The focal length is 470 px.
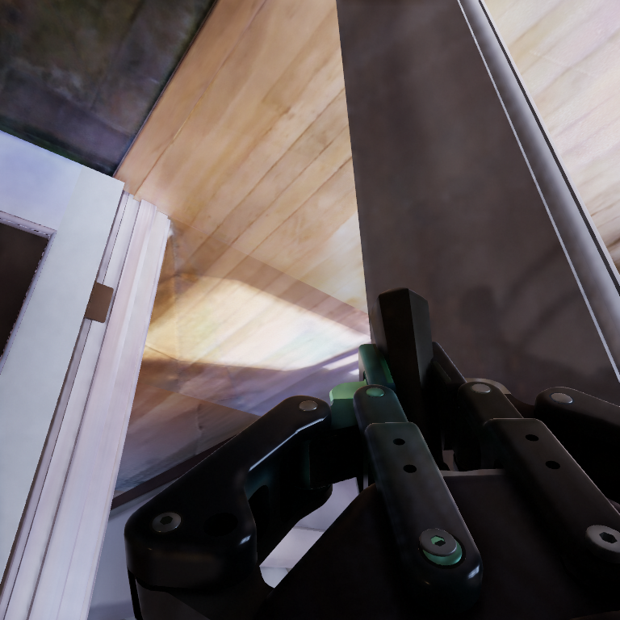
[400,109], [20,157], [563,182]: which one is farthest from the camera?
[20,157]

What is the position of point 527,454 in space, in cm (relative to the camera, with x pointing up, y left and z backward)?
(-2.9, -4.4, -9.4)

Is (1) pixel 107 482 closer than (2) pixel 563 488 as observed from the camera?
No

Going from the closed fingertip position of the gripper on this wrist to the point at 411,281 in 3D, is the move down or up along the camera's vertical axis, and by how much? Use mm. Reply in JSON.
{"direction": "up", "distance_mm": 36}

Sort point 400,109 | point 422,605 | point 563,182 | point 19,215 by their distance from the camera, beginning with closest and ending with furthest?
point 422,605 < point 563,182 < point 400,109 < point 19,215

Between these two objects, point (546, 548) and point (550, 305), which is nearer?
point (546, 548)

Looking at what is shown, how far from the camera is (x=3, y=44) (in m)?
0.895

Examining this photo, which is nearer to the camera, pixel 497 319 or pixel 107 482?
pixel 497 319

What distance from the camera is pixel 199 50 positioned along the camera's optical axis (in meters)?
0.883

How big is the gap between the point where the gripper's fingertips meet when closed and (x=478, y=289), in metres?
0.067

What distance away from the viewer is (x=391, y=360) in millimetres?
150

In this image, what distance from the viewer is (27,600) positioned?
2.294 ft

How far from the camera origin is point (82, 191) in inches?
40.65

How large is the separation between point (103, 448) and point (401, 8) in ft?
2.739

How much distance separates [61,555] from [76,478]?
4.65 inches

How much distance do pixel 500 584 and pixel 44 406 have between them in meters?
0.865

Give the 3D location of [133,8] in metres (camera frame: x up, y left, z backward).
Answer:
(0.546, 0.319, -0.847)

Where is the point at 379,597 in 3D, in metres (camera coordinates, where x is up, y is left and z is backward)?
(-0.042, -0.010, -0.069)

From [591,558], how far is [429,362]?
0.084 metres

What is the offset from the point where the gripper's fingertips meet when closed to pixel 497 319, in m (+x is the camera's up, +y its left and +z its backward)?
(0.017, -0.047, -0.026)

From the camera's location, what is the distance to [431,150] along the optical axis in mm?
274

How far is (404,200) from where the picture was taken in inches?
10.87

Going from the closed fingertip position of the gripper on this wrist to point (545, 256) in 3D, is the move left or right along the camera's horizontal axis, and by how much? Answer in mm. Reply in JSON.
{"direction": "right", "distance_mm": 64}

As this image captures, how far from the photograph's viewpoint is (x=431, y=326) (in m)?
0.225

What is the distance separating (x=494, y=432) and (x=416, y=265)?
0.507 ft

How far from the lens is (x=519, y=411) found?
124 mm

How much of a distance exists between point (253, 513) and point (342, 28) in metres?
0.462
